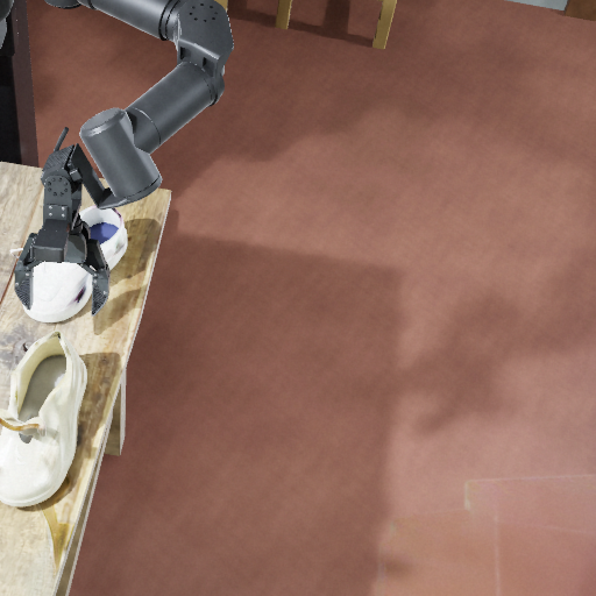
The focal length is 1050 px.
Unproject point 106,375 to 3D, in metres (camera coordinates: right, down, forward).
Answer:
(-0.320, 0.129, 1.758)

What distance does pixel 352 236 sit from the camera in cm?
322.1

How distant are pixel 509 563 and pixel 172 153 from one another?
1.620 metres

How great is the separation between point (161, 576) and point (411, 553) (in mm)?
613

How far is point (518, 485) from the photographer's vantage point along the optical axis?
108.45 inches

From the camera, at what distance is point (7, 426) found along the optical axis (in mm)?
1489

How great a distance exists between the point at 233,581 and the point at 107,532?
12.70 inches

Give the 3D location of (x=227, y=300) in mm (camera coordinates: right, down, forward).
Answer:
(-201, 8, 3000)

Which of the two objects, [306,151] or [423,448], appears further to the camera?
[306,151]

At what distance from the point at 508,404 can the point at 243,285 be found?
81.8 cm

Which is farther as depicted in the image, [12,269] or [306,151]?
[306,151]

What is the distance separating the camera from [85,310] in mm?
1835

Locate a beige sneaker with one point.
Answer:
(51, 453)

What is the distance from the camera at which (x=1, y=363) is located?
174.4cm

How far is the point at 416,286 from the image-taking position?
313.1cm

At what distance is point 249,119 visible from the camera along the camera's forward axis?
348.4 centimetres

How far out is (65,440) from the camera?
162.8 centimetres

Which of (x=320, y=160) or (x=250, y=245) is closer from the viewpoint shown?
(x=250, y=245)
